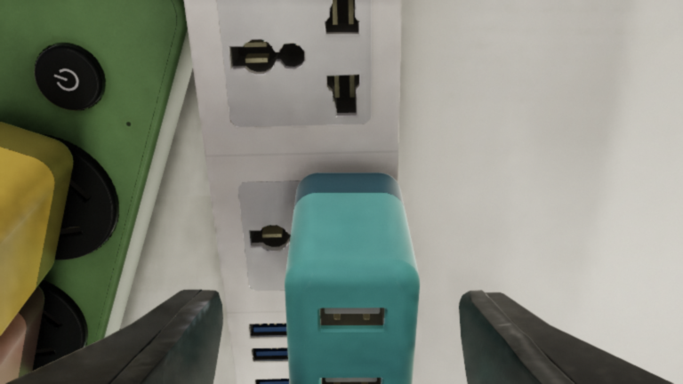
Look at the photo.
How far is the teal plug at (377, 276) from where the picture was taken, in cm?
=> 11.4 cm
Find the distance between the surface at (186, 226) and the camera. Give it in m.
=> 0.198 m
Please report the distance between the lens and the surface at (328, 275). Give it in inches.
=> 4.5 in
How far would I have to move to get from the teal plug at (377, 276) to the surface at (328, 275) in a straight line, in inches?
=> 0.4 in
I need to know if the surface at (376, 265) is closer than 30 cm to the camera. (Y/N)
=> Y
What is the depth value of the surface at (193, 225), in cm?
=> 19.8 cm
